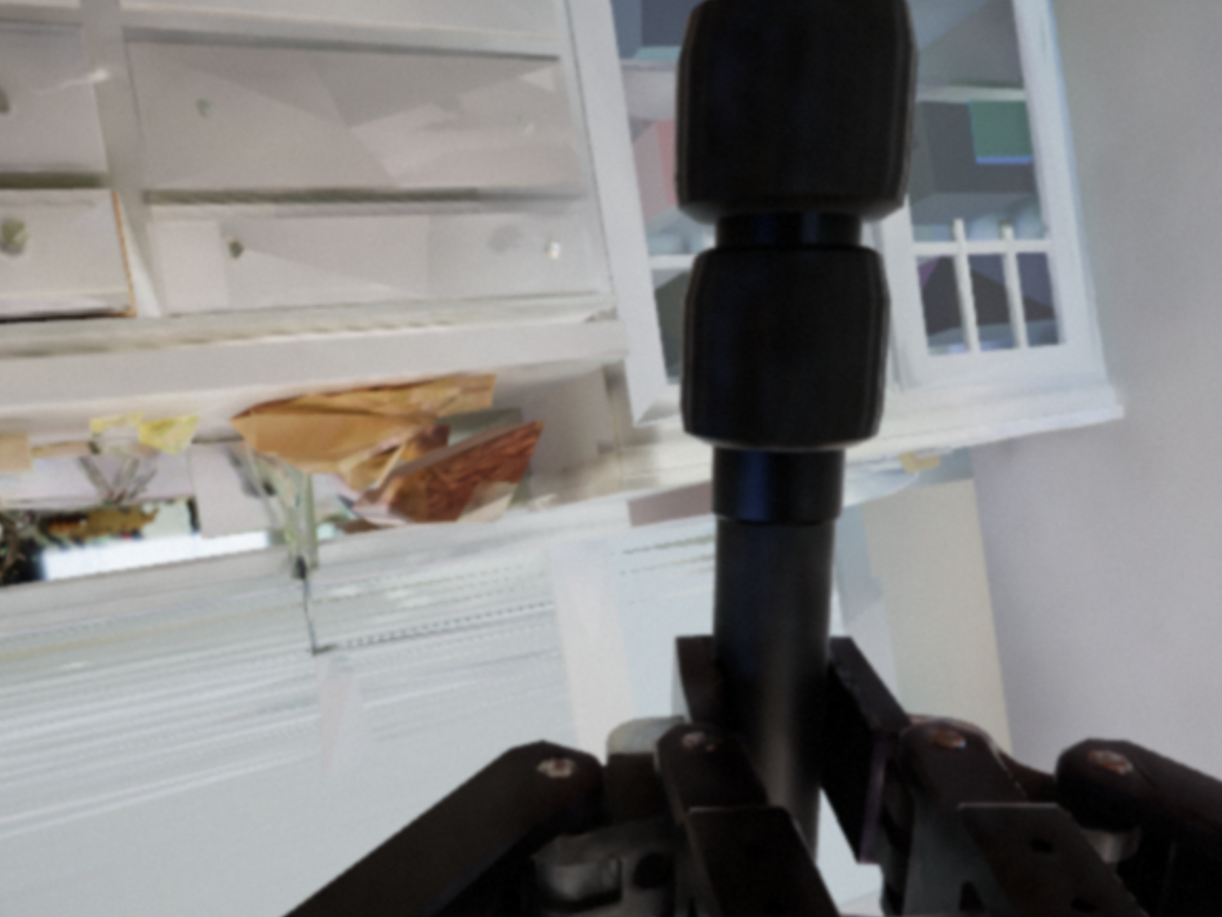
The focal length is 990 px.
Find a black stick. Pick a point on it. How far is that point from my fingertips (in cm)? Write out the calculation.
Where the fingertips would meet: pixel (756, 691), depth ≈ 17.2 cm
Black stick: pixel (766, 83), depth ≈ 12.8 cm
Ahead = object depth - fingertip depth = 12.8 - 17.2 = -4.4 cm
Right of the fingertips ≈ -0.5 cm
Down from the fingertips ≈ -8.4 cm
Straight-line distance = √(ahead² + right² + down²) = √((-4.4)² + (-0.5)² + (-8.4)²) = 9.5 cm
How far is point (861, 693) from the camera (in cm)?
14.6
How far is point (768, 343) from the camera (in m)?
0.14
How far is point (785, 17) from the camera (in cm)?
12.6
